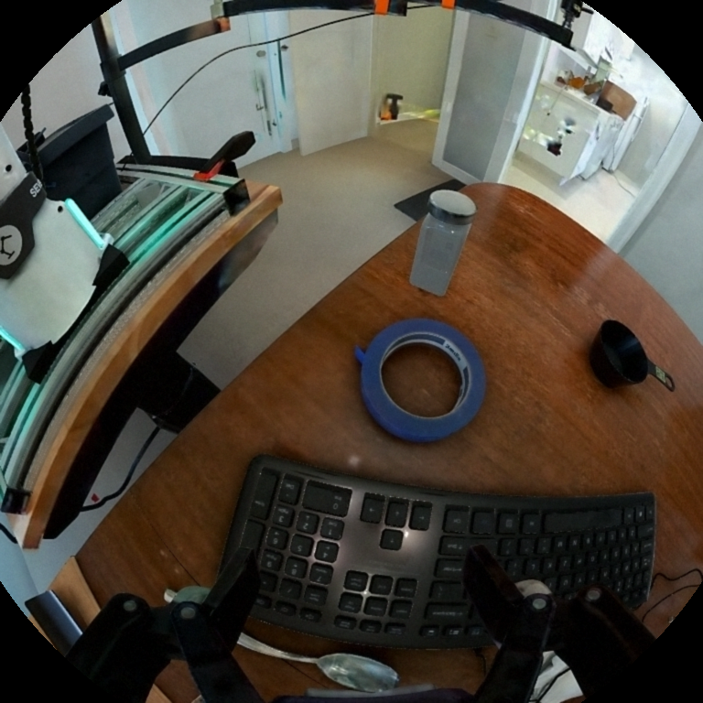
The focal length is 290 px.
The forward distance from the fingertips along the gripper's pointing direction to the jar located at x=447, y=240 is 12.2 centimeters.
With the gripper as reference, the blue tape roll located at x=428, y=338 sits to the right.
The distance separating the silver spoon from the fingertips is 17.7 centimeters.
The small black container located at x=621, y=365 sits 38.8 centimeters from the gripper's fingertips.
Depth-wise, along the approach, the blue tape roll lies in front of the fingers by 15.1 centimeters.
